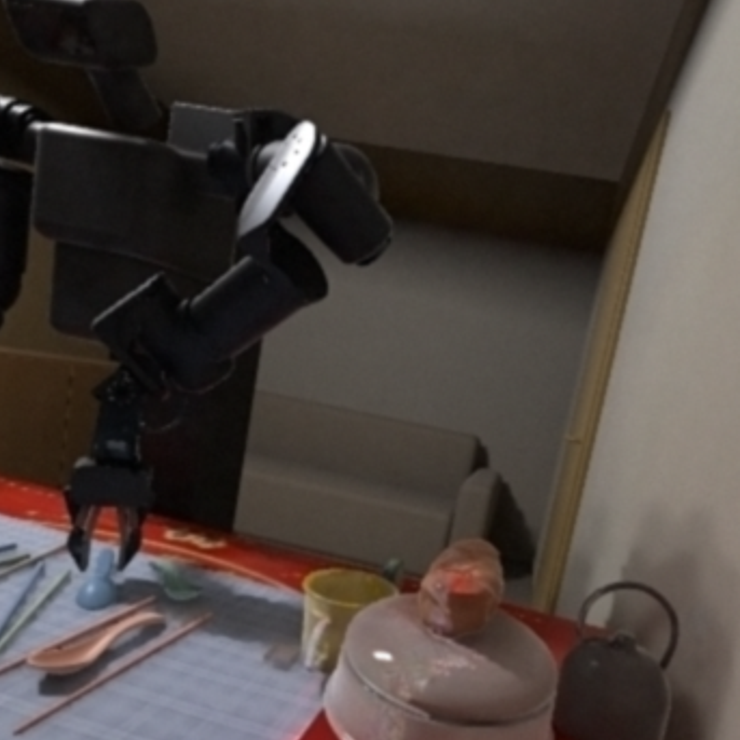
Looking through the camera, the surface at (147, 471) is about 685 mm away.
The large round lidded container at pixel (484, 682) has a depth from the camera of 347 mm.
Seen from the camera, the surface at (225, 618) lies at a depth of 614 mm.
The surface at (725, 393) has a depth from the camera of 560 mm.
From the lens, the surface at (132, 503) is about 672 mm away.
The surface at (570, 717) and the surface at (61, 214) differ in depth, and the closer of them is the surface at (570, 717).
